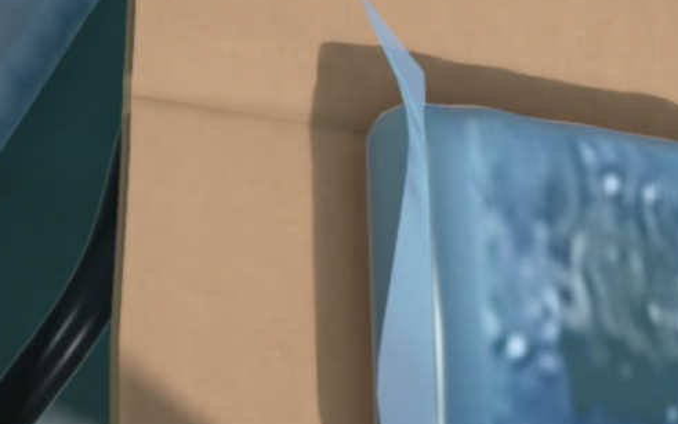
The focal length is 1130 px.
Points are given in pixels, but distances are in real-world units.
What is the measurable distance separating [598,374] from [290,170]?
0.04m

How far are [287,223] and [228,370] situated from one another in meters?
0.02

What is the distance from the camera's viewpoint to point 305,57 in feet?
0.41

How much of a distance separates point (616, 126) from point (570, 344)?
0.04 meters

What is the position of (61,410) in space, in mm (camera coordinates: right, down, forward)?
(-88, 63, 367)

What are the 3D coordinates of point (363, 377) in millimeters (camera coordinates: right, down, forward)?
(3, 18, 121)

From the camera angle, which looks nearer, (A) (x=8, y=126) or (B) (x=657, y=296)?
(B) (x=657, y=296)

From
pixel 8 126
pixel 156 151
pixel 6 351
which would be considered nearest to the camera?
pixel 156 151

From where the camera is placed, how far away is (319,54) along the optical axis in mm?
124

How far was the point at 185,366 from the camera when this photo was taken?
0.11 meters

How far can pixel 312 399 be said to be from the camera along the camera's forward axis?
11.8cm

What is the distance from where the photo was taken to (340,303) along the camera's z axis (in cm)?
12.1

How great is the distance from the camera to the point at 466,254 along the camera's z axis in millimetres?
113

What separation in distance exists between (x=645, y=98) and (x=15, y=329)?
261mm

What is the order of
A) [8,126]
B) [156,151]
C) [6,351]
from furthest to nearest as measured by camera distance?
[6,351]
[8,126]
[156,151]

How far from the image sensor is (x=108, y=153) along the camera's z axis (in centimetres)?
39.0

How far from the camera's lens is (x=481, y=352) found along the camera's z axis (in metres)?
0.11

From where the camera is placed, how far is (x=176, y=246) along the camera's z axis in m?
0.11

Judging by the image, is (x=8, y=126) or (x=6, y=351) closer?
(x=8, y=126)

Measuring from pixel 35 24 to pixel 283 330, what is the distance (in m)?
0.18

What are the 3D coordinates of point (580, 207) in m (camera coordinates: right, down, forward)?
(0.027, 0.000, 0.124)

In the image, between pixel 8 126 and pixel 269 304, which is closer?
pixel 269 304

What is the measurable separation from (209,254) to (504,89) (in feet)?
0.15
